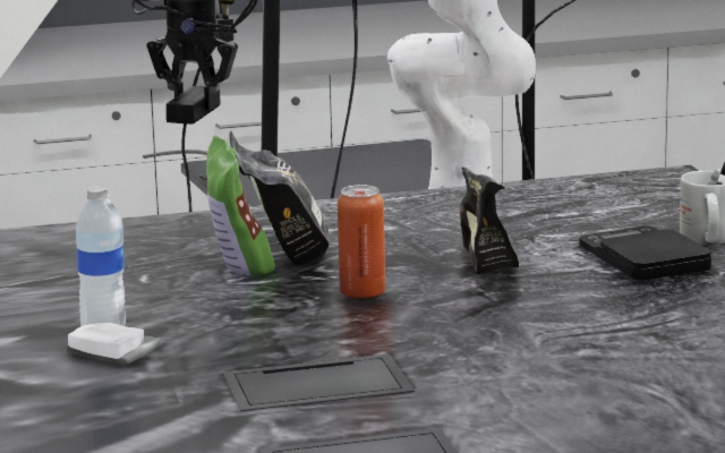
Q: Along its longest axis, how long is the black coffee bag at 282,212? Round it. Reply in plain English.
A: 20 centimeters or so.
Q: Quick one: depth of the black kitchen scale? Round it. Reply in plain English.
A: The black kitchen scale sits about 311 centimeters away.
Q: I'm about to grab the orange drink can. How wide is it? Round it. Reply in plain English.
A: Around 6 centimeters across.
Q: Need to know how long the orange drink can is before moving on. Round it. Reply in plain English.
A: 17 centimeters, roughly.
